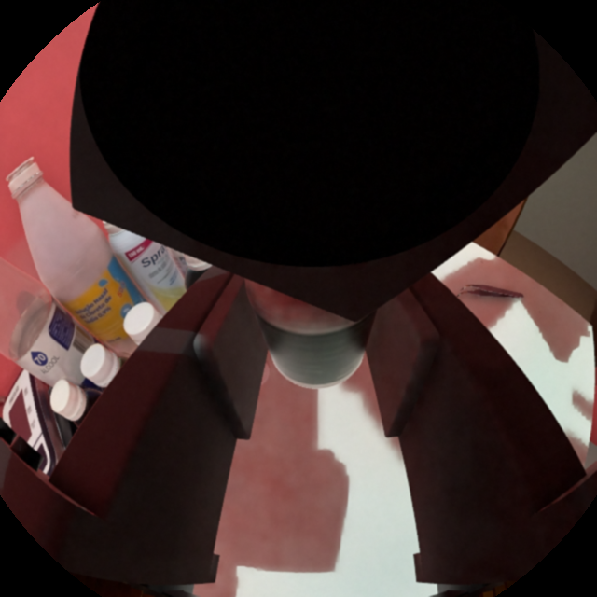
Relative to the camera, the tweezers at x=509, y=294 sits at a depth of 22.8 cm.
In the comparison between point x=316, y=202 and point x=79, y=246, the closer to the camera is point x=316, y=202.
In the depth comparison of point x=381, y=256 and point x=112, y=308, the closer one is point x=381, y=256.
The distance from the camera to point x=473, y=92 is 1.1 cm.
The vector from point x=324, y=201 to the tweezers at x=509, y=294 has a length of 33.3 cm.
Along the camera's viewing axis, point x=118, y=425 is 1.8 cm out.
